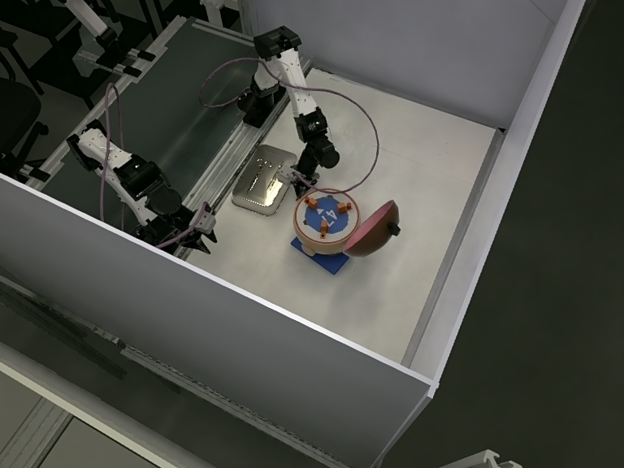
Find the real distance, not the image one, between the silver metal tray located at column 240, row 198 and the spot at pixel column 270, row 402.
1: 74 cm
2: 160 cm
Answer:
1: 74 cm
Depth of the blue disc located at column 322, row 210 from the viewer?
1: 145 cm
2: 101 cm
Answer:
1: 145 cm
Using depth, how far is the spot at pixel column 160, row 140 from the blue disc located at column 322, row 210?
1: 111 cm
2: 68 cm
Answer:
2: 68 cm
Between the spot at pixel column 270, row 402 and the silver metal tray located at column 240, row 198, what's closest to the camera?
1: the silver metal tray located at column 240, row 198
2: the spot at pixel column 270, row 402
Answer:
2: the spot at pixel column 270, row 402
how far the spot at pixel column 424, row 67 from the spot at pixel column 114, row 114
1: 220 cm
2: 109 cm
3: 27 cm
4: 54 cm
Answer:
2: 109 cm
the spot at pixel column 177, row 74 further than 360 cm from cam
1: No
2: Yes
Answer:
1: No
Hey, which is nearer the camera, the spot at pixel column 431, row 103 or the spot at pixel column 300, row 351?
1: the spot at pixel column 431, row 103
2: the spot at pixel column 300, row 351
Answer:
2: the spot at pixel column 300, row 351
Estimate the real-world distance between the spot at pixel column 431, row 103 and the spot at pixel column 300, row 351.
1: 147 cm
2: 78 cm
Answer:
1: 147 cm
